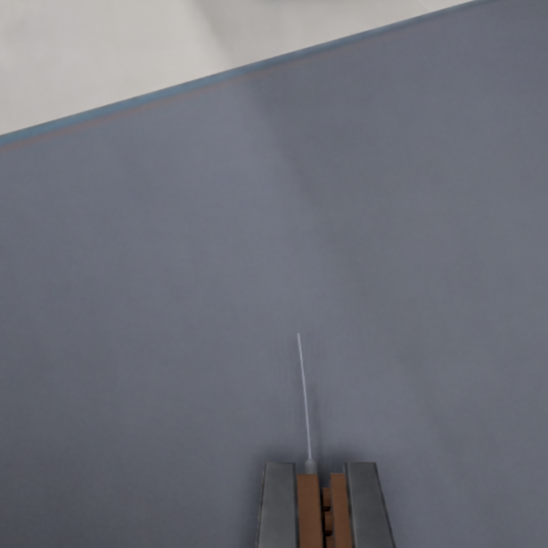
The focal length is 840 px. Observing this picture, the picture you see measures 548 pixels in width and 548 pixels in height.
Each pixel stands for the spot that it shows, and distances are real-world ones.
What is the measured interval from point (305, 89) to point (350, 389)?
0.192 ft

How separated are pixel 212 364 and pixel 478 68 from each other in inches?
3.03

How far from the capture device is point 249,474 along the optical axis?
13.9cm

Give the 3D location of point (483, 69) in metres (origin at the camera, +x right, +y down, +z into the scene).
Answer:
(0.040, -0.039, 0.165)

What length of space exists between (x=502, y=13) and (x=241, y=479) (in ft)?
0.339

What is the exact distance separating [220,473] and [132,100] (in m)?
0.072

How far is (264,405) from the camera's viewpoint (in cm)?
14.3

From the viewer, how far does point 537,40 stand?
0.546 feet

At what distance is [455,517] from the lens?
13.7 cm

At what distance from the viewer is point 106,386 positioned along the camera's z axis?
144 millimetres

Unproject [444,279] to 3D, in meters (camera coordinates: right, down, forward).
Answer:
(0.031, 0.001, 0.152)

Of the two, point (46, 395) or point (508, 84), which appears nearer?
point (46, 395)

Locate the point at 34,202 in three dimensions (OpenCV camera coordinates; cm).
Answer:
(-4.4, -1.3, 15.4)

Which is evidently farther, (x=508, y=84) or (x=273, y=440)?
(x=508, y=84)

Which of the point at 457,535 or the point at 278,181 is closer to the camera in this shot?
the point at 457,535

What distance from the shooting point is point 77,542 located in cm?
13.4

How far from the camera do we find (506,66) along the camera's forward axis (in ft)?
0.541

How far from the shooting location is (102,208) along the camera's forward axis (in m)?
0.154

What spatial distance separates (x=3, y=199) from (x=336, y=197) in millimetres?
61

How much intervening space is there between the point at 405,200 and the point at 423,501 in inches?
2.15

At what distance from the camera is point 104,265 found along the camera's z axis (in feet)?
0.494
